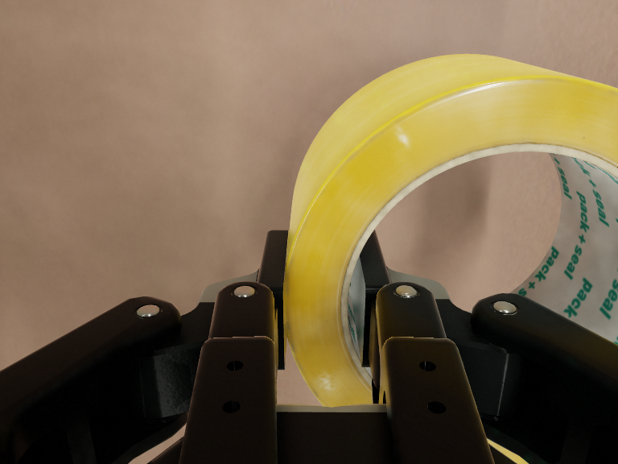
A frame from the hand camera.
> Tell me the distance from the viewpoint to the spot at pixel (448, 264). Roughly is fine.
Approximately 27 cm.
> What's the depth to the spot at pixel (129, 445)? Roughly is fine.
10 cm or so.
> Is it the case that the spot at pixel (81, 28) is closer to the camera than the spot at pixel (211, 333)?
Nope
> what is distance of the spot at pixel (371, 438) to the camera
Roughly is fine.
I'd say 8 cm.
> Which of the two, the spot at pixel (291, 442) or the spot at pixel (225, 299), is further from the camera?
The spot at pixel (225, 299), it's more distant.
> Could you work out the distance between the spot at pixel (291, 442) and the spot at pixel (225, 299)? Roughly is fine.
They're about 4 cm apart.
